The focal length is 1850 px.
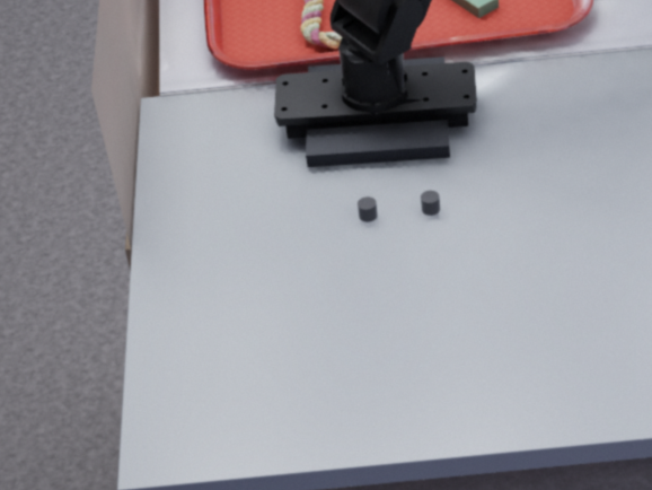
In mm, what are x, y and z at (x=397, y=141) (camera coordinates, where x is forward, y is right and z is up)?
(1805, 70, 101)

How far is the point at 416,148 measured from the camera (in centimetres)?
179.6

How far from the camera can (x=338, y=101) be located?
1.83 m

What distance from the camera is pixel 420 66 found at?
1.86 meters

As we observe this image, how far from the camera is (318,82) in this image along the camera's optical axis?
6.081 ft

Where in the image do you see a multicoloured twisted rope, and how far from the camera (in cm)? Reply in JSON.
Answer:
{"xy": [320, 38], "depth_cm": 192.4}

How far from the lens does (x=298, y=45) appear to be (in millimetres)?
1944

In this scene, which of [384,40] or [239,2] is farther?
[239,2]

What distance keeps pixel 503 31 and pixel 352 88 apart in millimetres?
197

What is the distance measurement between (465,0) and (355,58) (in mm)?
221

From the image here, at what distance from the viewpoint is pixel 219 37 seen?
195.9 cm

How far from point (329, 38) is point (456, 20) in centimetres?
13.6

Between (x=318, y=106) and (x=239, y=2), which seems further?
(x=239, y=2)

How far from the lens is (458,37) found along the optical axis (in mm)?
1902

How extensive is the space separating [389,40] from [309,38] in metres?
0.20

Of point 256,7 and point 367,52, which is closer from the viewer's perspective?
point 367,52

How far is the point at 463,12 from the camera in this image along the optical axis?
6.418ft

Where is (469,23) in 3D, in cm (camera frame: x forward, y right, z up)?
(194.2, 15.1, 23.3)
